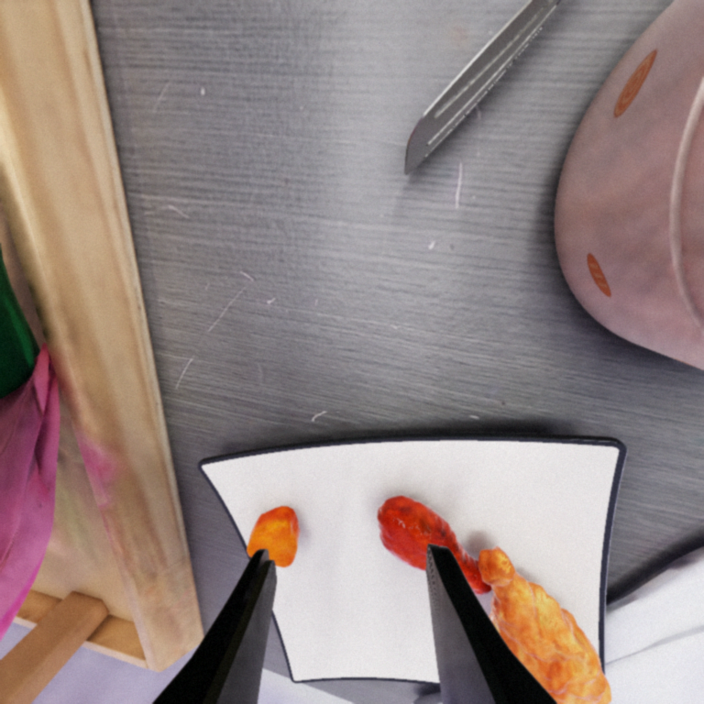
How much distance lies between the point at 82,308 and the point at 579,664, point to point (m)? Roughly is fine.
=> ~0.31 meters
Tell me whether the point at 468,606 is closer to the camera than the point at 552,301. Write 1 for yes and 0 for no.
=> 1
Is it the point at 82,308 or the point at 666,328 that's farther from the camera?
=> the point at 82,308
Using depth, how far is the point at 552,301 from the point at 301,407 (m)? Roughly is fine.
=> ~0.14 meters
Please compute the straight-line distance between the point at 666,328 and the point at 468,606. Measure in m. Roughly is fine.
=> ~0.09 meters
In this photo, does the point at 579,664 lie less than 0.3 meters from the point the shot was taken from? Write 1 for yes and 0 for no.
=> 1
Checking: how far is the point at 301,407 from my camera right now (m)? Roughly is fine.
=> ~0.17 meters
How far away from the viewer does the point at 199,120 sit (m)? Roughly is fine.
=> ~0.13 meters
